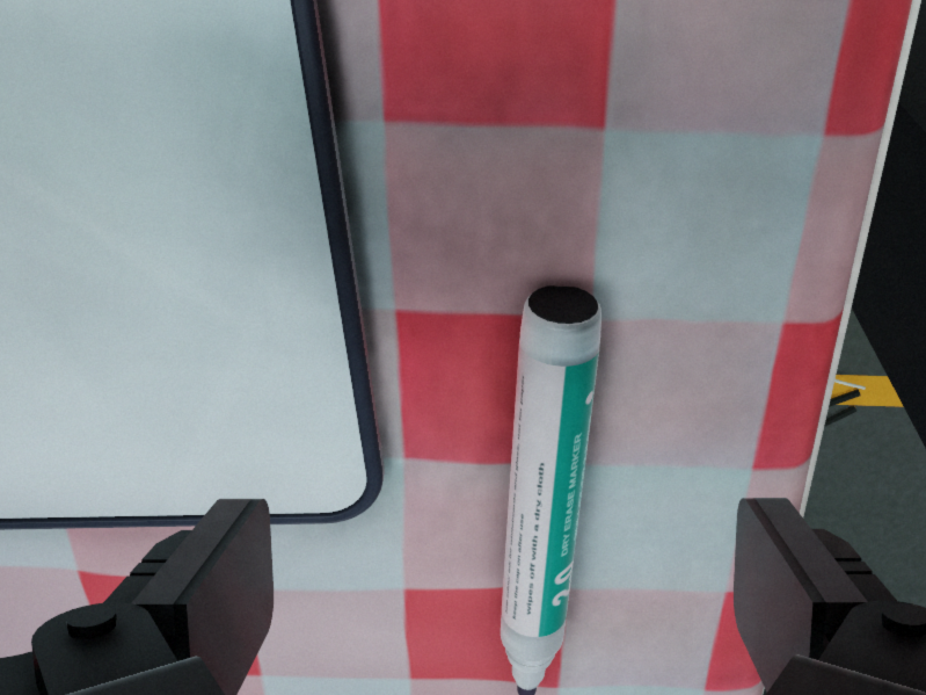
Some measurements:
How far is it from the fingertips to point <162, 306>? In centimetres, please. 8.8 cm
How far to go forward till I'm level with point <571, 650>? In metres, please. 0.089 m
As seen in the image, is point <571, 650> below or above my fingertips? Below
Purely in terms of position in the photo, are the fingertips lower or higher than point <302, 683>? Higher
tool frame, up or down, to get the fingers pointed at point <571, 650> Down
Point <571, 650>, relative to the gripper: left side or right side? Right
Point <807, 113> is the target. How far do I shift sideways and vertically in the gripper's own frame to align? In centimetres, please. Right by 5.5 cm, up by 6.9 cm
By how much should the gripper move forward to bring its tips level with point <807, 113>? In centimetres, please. 3.4 cm
